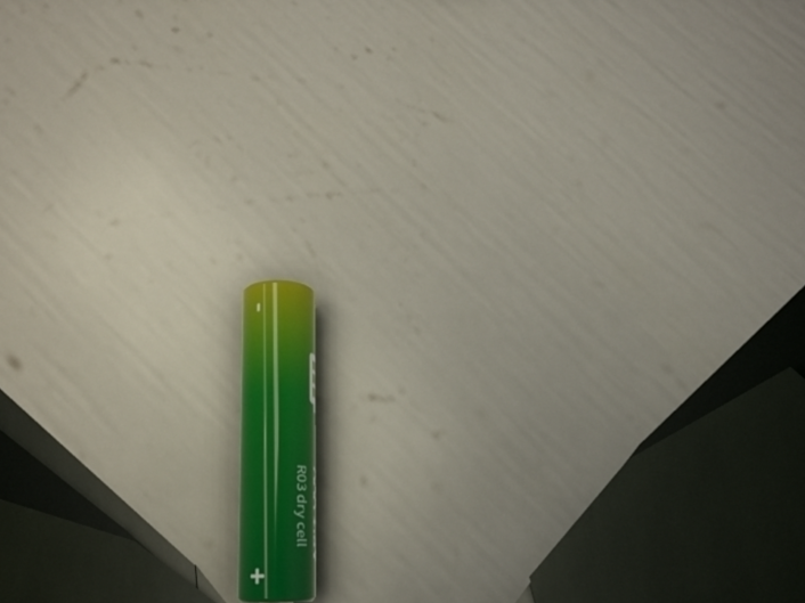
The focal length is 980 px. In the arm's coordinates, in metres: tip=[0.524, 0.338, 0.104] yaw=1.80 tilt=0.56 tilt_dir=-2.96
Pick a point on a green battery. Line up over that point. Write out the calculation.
Green battery: at (283, 542)
Where the gripper would land: (356, 579)
Offset right in the picture ≈ -0.009 m
Offset up in the picture ≈ 0.004 m
Picture right, in the arm's axes = (cos(yaw), sin(yaw)) = (cos(1.80), sin(1.80)) = (-0.227, 0.974)
Picture up, in the arm's axes = (-sin(yaw), cos(yaw)) = (-0.974, -0.227)
Move = offset right × picture right + offset up × picture up = -0.009 × (-0.227, 0.974) + 0.004 × (-0.974, -0.227) = (-0.002, -0.010) m
Target = tip + move = (0.524, 0.338) + (-0.002, -0.010) = (0.522, 0.328) m
Distance to move = √((-0.002)² + (-0.010)²) = 0.010 m
Lined up to begin with (within 0.02 m)? 0.010 < 0.02, so yes
